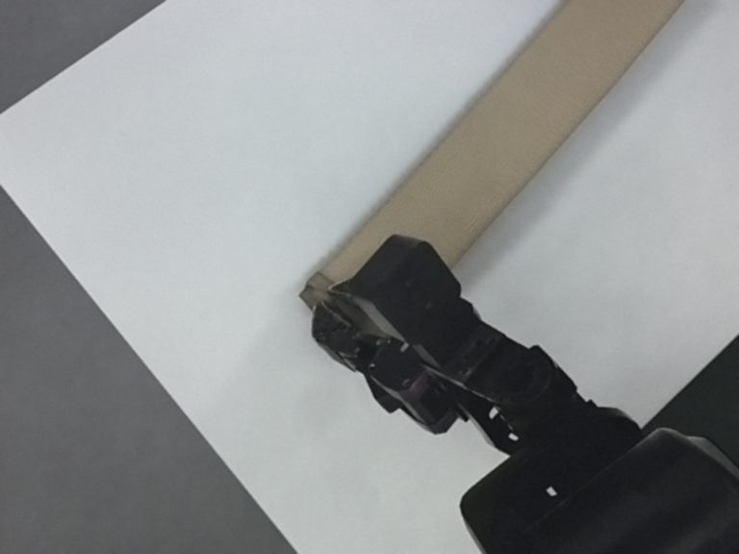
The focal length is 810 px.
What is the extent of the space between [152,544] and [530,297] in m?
0.960

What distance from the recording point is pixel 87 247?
730 millimetres

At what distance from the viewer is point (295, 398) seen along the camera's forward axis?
0.703m

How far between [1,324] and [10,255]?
0.135 meters

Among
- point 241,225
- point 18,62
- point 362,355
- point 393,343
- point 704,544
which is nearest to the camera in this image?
point 704,544

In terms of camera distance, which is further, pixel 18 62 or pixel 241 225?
pixel 18 62

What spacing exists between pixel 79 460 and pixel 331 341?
0.994 metres

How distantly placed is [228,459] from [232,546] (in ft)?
2.623

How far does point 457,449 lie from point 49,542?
0.996 metres

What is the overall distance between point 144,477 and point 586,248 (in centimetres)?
98.8

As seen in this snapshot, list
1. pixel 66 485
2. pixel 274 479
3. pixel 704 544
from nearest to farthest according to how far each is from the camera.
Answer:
pixel 704 544, pixel 274 479, pixel 66 485

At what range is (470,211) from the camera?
2.365 ft

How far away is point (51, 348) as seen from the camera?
4.923 feet

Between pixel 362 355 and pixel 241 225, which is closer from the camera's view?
pixel 362 355

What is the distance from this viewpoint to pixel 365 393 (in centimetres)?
70.7

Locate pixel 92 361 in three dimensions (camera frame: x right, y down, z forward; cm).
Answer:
(-50.8, 15.5, 149.6)

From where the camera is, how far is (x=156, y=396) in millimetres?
1481

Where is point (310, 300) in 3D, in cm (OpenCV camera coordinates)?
(-5.1, 2.0, 69.6)

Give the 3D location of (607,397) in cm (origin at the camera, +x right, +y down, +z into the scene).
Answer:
(20.9, 10.6, 71.6)

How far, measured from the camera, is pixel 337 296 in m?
0.679

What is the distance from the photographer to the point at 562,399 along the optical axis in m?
0.439

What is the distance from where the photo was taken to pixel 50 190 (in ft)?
2.437

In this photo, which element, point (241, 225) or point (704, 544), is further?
point (241, 225)
